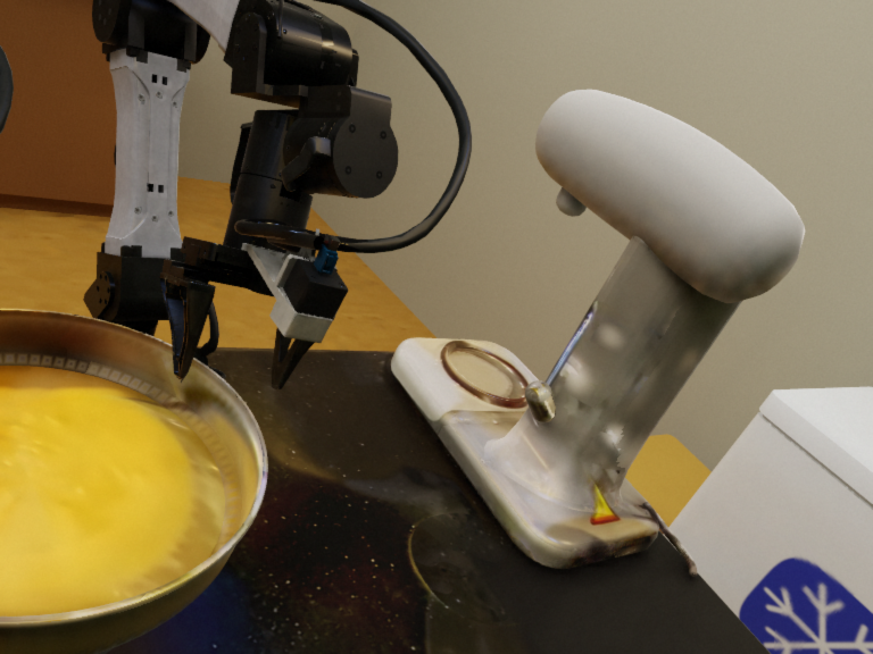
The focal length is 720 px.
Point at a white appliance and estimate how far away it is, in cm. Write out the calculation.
Position in the image: (580, 466)
Opposite edges: (487, 505), (716, 142)
Apparent size = √((716 - 487)² + (505 - 142)²) = 429 px
Physical size ≈ 48.0 cm
Distance = focal length × physical size / apparent size = 720 × 48.0 / 429 = 80.6 cm
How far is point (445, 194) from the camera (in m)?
0.50
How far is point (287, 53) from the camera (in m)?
0.50
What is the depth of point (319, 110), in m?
0.49
